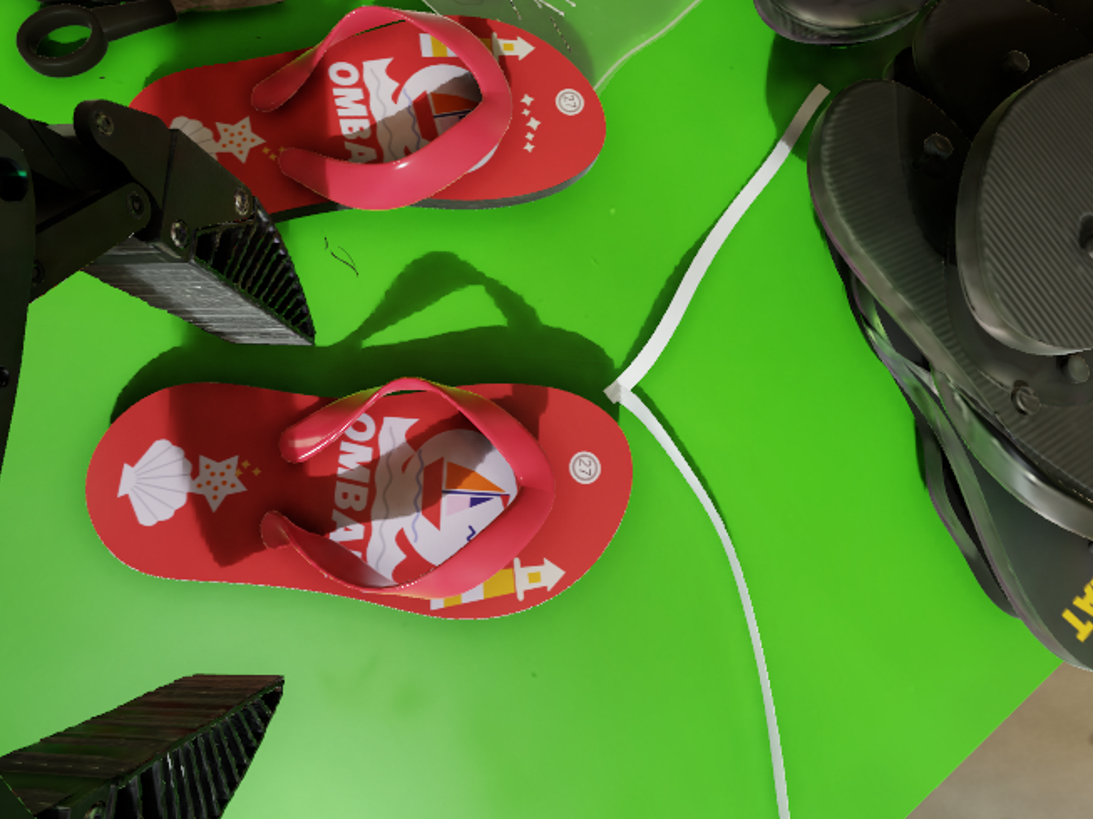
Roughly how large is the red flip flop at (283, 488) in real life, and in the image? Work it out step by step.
Real span ≈ 17.1 cm
Opposite edges: (87, 476), (625, 510)
Span in the image = √((625 - 87)² + (510 - 476)²) = 539 px
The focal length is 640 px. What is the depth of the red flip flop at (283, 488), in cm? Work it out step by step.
Depth = focal length × real span / span in the image = 640 × 17.1 / 539 = 20.3 cm
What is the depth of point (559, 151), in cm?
24.5
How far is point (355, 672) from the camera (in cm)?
21.1
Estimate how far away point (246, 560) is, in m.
0.197
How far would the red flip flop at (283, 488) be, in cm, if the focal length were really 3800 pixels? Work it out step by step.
Depth = focal length × real span / span in the image = 3800 × 17.1 / 539 = 120.6 cm
